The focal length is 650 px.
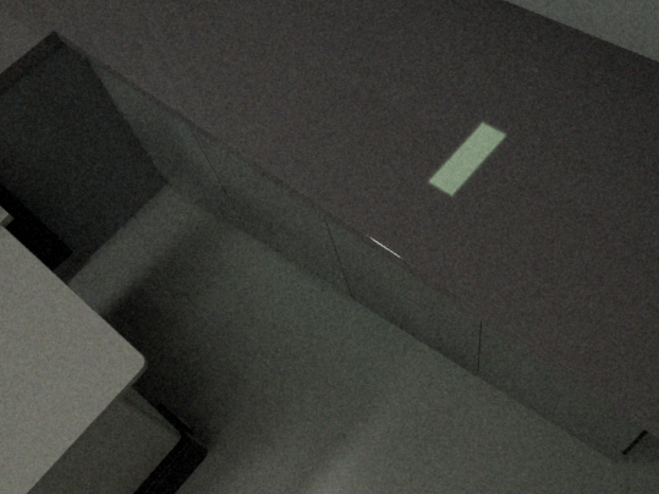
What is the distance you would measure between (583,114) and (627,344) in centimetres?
46.3

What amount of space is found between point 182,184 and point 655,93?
1.509m

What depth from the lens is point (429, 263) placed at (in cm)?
115.8

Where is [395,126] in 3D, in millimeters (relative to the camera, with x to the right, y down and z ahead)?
(133, -244, 1321)

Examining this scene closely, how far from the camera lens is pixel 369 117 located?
134.4cm

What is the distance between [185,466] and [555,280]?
1.106 metres

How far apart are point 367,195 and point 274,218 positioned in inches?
26.68

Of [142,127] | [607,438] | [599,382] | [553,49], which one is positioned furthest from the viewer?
[142,127]

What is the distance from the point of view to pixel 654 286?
3.506ft

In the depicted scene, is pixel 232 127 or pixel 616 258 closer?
pixel 616 258

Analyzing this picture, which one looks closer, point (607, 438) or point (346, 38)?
point (346, 38)

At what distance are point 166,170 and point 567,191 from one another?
1.462 m

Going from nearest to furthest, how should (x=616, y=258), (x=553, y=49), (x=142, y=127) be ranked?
(x=616, y=258) → (x=553, y=49) → (x=142, y=127)

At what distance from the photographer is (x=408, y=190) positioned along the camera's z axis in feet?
4.072

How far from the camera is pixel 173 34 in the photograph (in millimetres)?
1580

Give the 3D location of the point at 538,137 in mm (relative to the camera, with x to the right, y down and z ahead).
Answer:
(396, -208, 1248)

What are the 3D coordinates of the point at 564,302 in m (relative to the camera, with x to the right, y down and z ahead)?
(0.384, 0.091, 1.081)

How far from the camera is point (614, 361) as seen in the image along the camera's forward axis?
1.022 meters

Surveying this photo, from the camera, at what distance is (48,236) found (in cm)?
206.4

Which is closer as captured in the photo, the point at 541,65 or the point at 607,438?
the point at 541,65

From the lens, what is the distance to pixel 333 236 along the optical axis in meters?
1.691

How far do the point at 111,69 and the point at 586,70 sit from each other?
3.518 ft

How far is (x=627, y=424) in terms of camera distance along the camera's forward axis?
1.442 m
